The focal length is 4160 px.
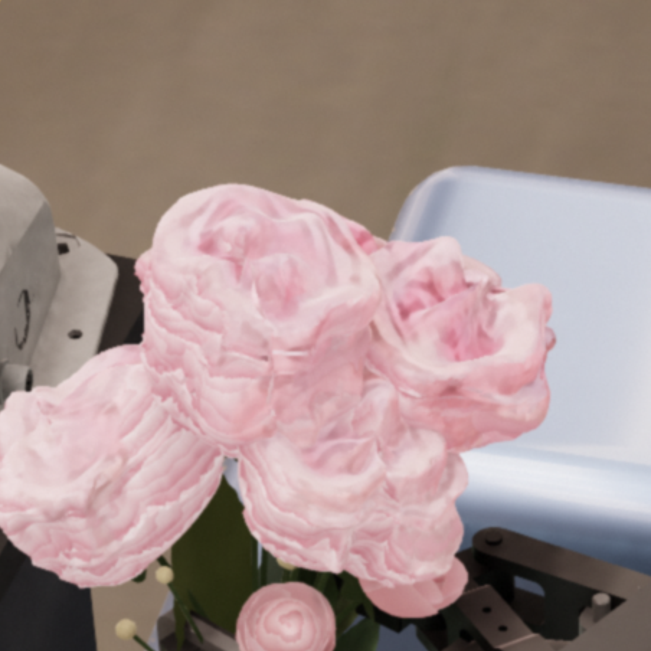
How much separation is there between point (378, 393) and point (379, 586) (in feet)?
0.200

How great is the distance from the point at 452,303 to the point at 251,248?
59mm

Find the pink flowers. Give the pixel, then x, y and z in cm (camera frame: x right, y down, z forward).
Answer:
(399, 359), at (1.9, 0.9, 107.1)

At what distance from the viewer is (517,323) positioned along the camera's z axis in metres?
1.092

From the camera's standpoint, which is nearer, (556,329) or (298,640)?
(298,640)

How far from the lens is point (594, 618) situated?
1.126 m

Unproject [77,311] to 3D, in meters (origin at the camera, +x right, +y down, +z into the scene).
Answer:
(-0.099, -0.005, 1.660)

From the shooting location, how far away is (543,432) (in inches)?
62.24

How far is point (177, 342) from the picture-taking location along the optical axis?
1.058 m

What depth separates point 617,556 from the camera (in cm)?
156.4

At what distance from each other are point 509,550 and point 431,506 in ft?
0.276

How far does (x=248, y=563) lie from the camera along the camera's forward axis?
3.781 ft

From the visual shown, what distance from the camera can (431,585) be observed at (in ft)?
3.589

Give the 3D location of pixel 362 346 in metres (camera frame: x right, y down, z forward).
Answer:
(0.009, 0.005, 1.070)

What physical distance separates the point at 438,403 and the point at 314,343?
43 millimetres

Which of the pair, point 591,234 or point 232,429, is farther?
point 591,234

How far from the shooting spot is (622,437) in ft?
5.174
